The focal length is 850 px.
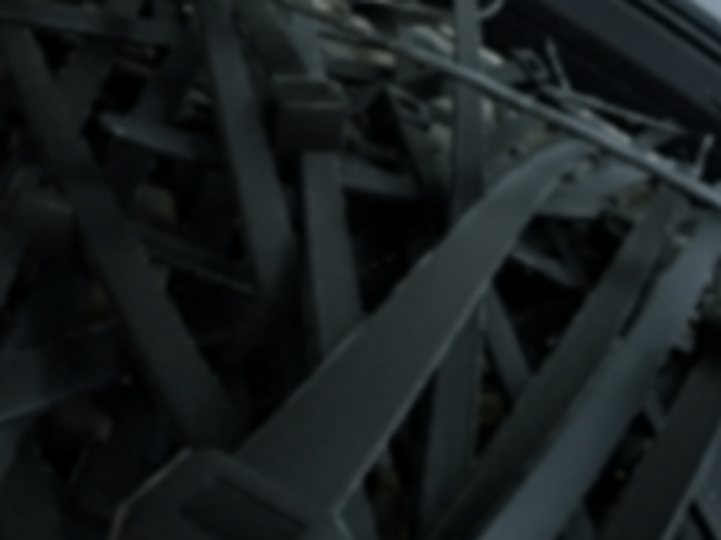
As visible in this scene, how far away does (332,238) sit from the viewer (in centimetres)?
6.7

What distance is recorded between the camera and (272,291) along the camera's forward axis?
0.060m

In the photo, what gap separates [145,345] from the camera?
55mm

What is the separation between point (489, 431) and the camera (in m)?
0.101

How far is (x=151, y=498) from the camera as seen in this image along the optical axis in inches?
1.11

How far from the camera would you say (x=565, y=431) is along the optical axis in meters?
0.062

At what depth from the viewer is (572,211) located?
0.129 meters
